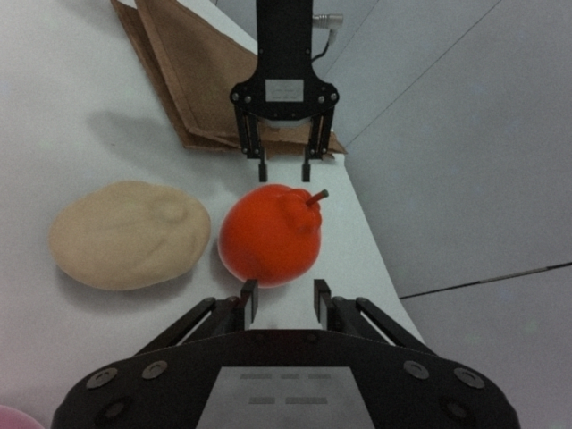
Question: How far do I shift left or right to line up with point (448, 148) (metres)? Leave out the unit. Positive means right.
Answer: +0.275

Question: State the up/down offset of point (448, 148) from the gripper's pointing line in the tool frame. [metres] Leave out the unit. Count down as positive.
Answer: -0.159

Question: My fingers need to get to point (203, 100). Left or right, up or down, forward or back, by how much each (metres)? Leave out the unit. Positive means right and down and forward.
Answer: -0.088, -0.170, +0.081

Question: What move in the gripper's own frame would carry the fingertips to point (345, 244) (metres)? Leave out the unit. Use signs: + is right and down and forward.
Answer: +0.089, -0.003, +0.155

Question: Distance from the jaw tips to point (448, 148) along the approach axis (metres)? Leave out the unit.
Answer: 0.191

